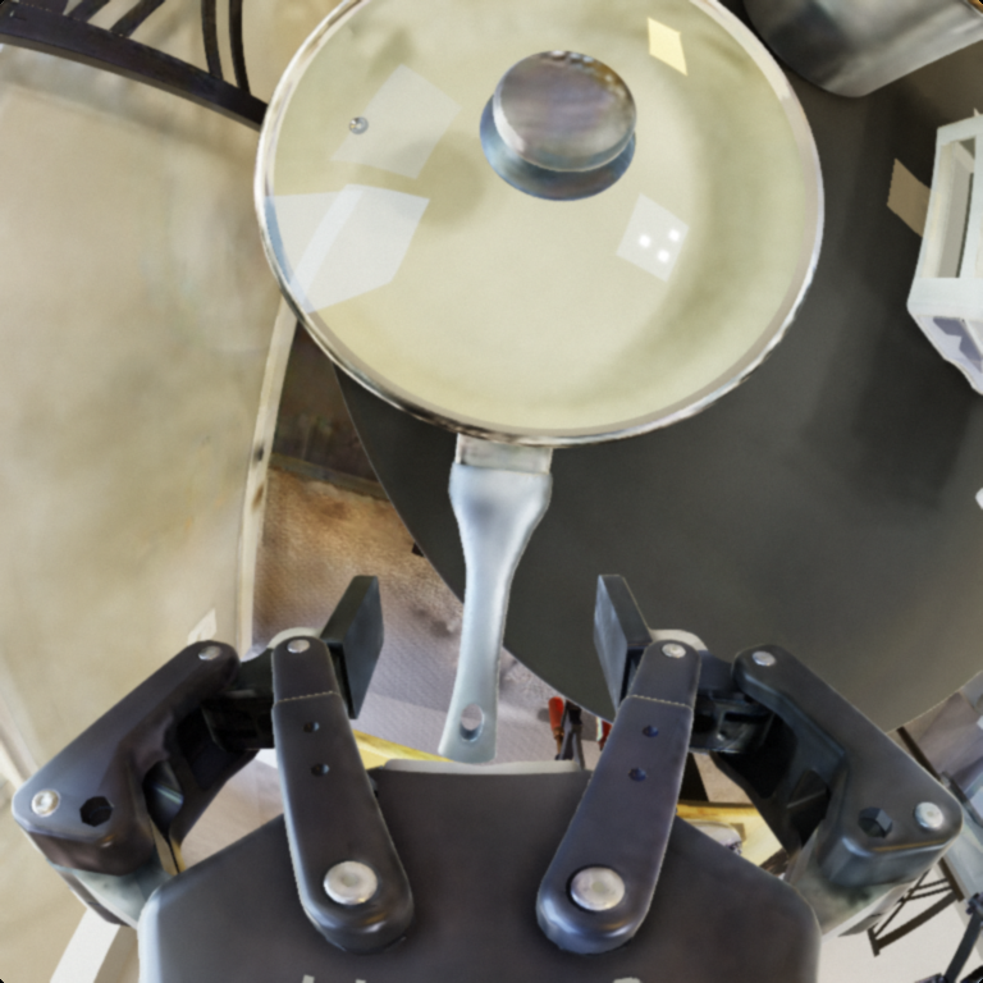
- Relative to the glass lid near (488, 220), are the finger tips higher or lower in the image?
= lower
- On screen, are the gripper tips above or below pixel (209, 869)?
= above
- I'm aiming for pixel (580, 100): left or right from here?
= right
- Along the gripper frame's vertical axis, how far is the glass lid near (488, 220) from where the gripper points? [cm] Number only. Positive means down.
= -12.5
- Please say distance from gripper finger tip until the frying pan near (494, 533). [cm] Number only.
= 8.9
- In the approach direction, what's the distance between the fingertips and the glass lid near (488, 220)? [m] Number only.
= 0.055
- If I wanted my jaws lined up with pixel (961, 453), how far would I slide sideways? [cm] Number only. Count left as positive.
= -41.7
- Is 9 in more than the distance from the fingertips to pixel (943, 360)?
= no
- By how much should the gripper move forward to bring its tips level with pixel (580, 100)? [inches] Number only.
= 0.7
